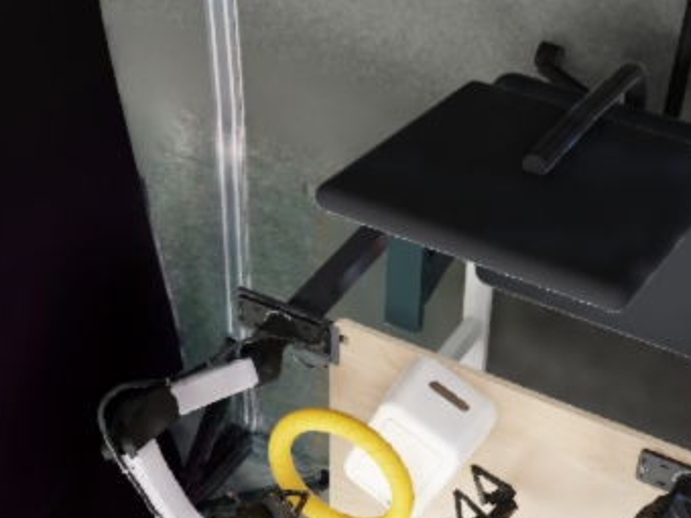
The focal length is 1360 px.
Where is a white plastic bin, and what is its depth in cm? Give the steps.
Location: (429, 456)
Edges: (380, 403), (459, 467)
Span in pixels = sqrt((459 - 380)^2 + (467 - 403)^2) = 102 px
Actual span ≈ 17.1 cm
Distance from the camera = focal length * actual span / span in pixels = 1360 * 17.1 / 102 = 228.0 cm
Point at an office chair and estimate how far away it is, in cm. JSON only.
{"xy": [568, 189], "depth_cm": 182.3}
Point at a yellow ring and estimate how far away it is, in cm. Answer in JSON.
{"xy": [318, 419], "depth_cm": 231.5}
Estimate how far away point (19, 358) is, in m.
3.255
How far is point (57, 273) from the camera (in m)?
3.282
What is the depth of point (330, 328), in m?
2.491
